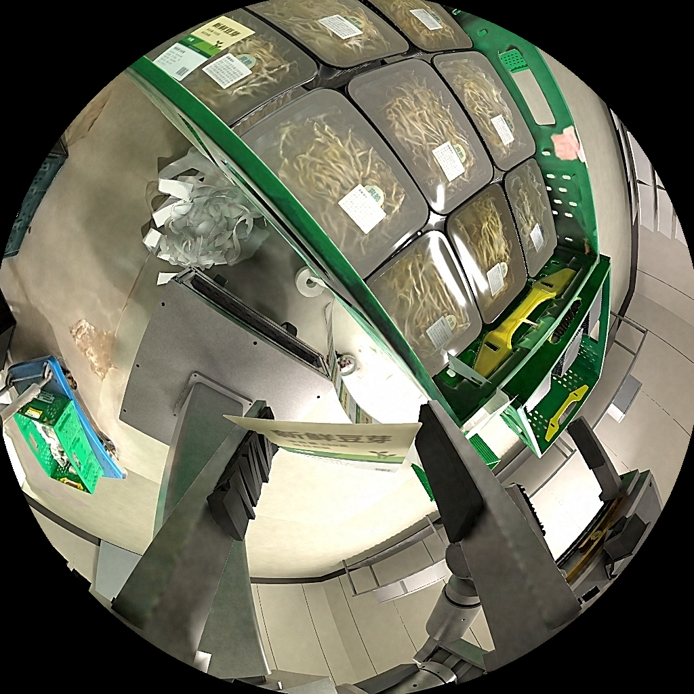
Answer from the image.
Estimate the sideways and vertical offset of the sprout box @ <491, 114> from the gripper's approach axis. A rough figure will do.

The gripper should go 18 cm to the right and 29 cm up.

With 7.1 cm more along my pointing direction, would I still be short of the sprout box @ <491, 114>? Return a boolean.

True

